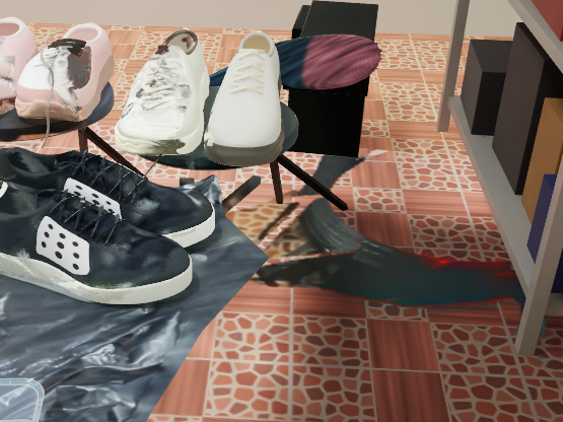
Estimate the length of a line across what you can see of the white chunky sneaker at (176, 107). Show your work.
Physical size: about 12.4 cm
Edge pixels: (130, 88), (203, 118)
Size in pixels = sqrt((203 - 130)^2 + (118 - 88)^2) = 79 px
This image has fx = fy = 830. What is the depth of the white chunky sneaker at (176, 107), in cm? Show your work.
Depth = focal length * physical size / size in pixels = 830 * 12.4 / 79 = 130.3 cm
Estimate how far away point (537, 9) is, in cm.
168.4
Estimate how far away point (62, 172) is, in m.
1.14
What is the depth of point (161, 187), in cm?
118.7
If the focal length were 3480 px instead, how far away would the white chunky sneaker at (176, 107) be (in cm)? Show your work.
Depth = focal length * physical size / size in pixels = 3480 * 12.4 / 79 = 546.2 cm
